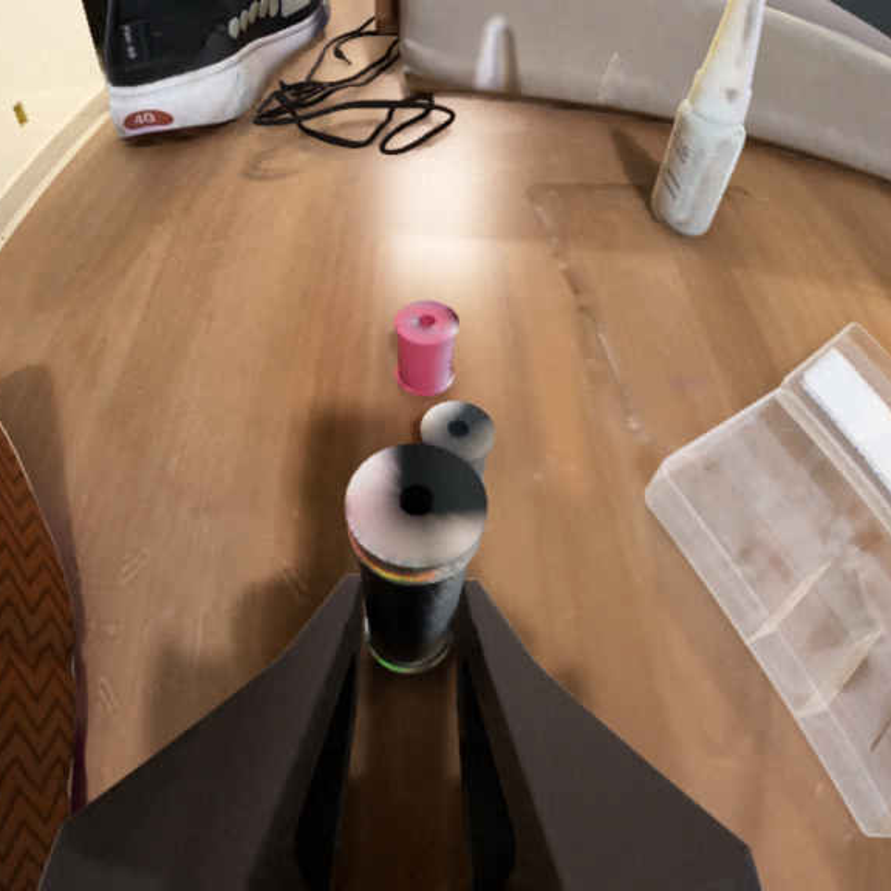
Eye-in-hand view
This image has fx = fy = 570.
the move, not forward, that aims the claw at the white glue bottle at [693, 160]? 10.9 cm to the right; 8.6 cm up
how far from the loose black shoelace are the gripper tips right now 23.4 cm
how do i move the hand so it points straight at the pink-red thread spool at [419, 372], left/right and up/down 0.1 cm to the right; 2.0 cm up
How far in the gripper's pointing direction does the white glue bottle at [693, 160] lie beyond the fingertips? 13.8 cm
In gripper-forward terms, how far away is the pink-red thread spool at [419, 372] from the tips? 6.9 cm
